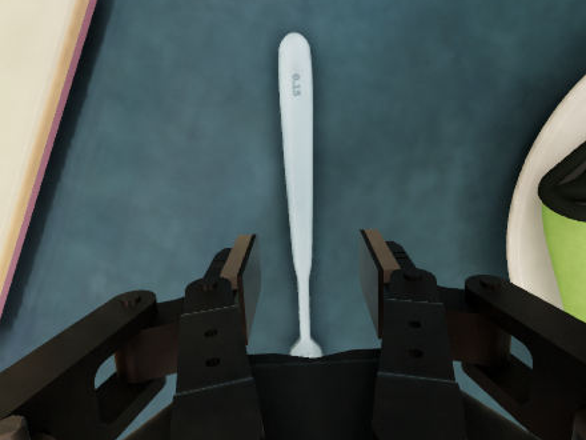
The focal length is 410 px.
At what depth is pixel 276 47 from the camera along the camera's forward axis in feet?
0.60

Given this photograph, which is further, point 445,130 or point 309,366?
point 445,130

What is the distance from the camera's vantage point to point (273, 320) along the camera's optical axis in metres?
0.23

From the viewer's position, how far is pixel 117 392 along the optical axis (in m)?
0.11

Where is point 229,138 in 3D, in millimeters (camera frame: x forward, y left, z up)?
(198, 30, 41)

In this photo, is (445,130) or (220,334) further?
(445,130)

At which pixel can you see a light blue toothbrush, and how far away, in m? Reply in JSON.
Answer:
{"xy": [296, 59], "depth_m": 0.178}

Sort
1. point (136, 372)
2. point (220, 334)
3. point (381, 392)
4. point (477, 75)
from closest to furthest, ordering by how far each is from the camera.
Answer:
point (381, 392)
point (220, 334)
point (136, 372)
point (477, 75)

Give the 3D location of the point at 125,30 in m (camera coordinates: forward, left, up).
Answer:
(0.183, 0.076, 0.087)

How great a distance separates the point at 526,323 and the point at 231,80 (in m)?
0.15

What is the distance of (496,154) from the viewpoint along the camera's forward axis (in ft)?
0.65

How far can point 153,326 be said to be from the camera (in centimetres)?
10.7

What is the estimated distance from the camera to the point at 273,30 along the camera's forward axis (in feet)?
0.60

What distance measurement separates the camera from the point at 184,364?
0.249ft

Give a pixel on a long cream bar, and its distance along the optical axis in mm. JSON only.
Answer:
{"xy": [48, 151], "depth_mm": 196}

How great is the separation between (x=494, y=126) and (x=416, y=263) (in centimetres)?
8.0

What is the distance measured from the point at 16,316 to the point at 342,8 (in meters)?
0.23

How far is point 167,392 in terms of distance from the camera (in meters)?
0.24

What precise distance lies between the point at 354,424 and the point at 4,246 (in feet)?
0.62
